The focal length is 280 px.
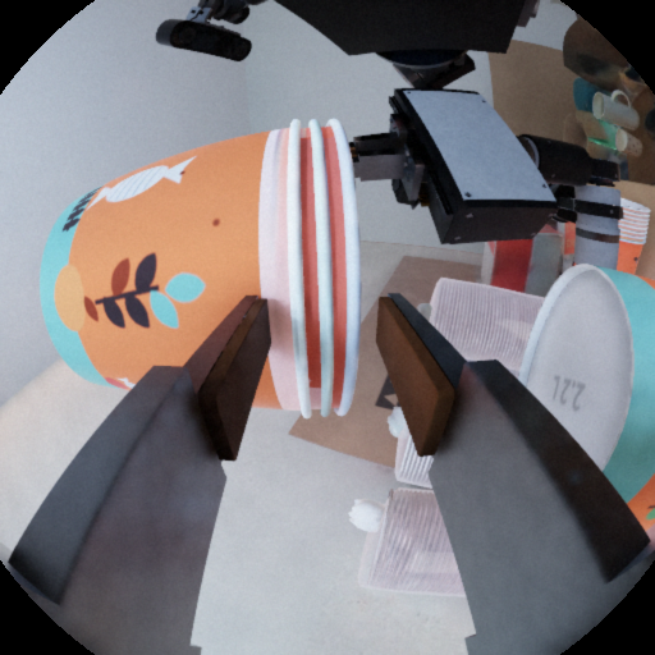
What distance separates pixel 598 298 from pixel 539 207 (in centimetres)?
7.4

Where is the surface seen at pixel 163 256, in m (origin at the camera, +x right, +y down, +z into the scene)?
(-0.055, -0.024, 0.080)

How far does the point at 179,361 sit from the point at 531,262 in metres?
1.305

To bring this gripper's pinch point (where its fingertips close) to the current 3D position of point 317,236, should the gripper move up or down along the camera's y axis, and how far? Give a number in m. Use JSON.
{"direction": "up", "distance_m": 0.024}

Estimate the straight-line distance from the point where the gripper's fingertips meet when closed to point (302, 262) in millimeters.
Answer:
18

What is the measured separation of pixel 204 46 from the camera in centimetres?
21.0

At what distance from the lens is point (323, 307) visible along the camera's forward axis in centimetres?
8.0

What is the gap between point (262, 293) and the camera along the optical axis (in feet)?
0.268

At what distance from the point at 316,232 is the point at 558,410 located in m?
0.151

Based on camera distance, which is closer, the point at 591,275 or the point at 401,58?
the point at 591,275

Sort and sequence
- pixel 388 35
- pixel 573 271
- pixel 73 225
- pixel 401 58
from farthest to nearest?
pixel 401 58 > pixel 388 35 > pixel 573 271 > pixel 73 225

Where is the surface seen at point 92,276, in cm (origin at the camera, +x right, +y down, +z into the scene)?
(-9.3, -2.0, 8.1)

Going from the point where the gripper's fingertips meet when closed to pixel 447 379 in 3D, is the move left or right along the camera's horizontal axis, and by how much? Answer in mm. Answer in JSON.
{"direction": "right", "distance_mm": 20}

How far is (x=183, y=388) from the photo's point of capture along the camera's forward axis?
0.033m

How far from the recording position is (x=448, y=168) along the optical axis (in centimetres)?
14.1

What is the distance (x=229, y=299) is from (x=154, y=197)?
5.3 centimetres

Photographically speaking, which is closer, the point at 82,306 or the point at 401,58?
the point at 82,306

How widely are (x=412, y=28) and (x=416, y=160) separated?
288mm

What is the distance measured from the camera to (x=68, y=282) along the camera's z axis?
8.2 cm

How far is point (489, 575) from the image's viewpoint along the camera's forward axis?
0.020 m

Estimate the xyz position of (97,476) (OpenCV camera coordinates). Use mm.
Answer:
(-21, 14, 16)

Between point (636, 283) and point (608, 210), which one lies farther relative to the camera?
point (608, 210)

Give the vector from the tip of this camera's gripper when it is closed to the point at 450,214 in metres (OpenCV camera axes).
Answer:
(0.074, -0.064, 0.059)

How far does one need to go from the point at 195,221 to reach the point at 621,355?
166 millimetres

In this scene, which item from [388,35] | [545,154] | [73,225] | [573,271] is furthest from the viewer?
[388,35]

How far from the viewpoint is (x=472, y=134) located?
0.146 m

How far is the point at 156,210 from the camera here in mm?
80
